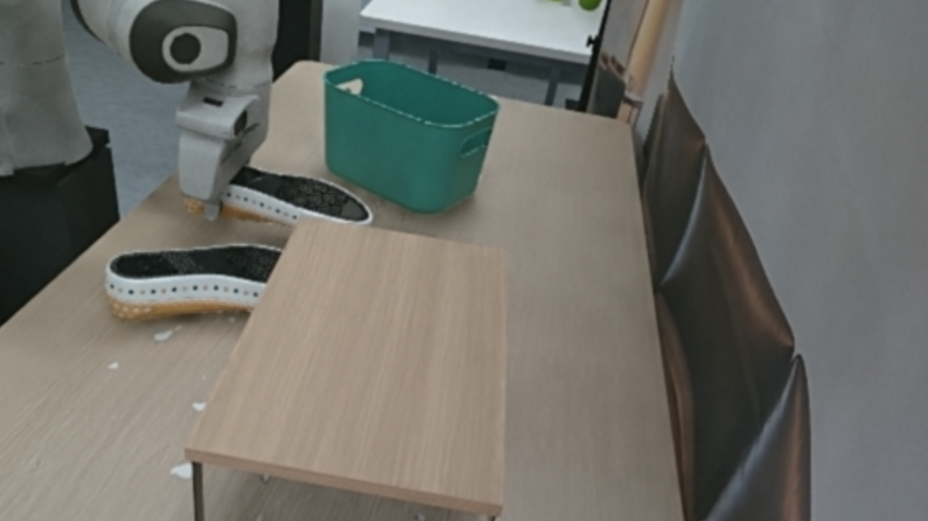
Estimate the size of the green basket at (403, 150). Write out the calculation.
Actual span ≈ 24.3 cm
Edge pixels: (325, 108), (482, 164)
Span in pixels = √((482 - 325)² + (164 - 108)²) = 167 px
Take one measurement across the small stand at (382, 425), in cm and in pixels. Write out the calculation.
Actual span ≈ 19.7 cm
Edge pixels: (211, 393), (504, 448)
Span in pixels = √((504 - 211)² + (448 - 393)²) = 298 px
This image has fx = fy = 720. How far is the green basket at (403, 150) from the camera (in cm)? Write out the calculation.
Depth = focal length × actual span / span in pixels = 720 × 24.3 / 167 = 104.8 cm
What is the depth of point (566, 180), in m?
1.200
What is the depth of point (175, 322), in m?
0.788
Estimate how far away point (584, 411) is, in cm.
75.0
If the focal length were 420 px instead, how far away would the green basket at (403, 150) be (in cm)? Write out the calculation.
Depth = focal length × actual span / span in pixels = 420 × 24.3 / 167 = 61.1 cm
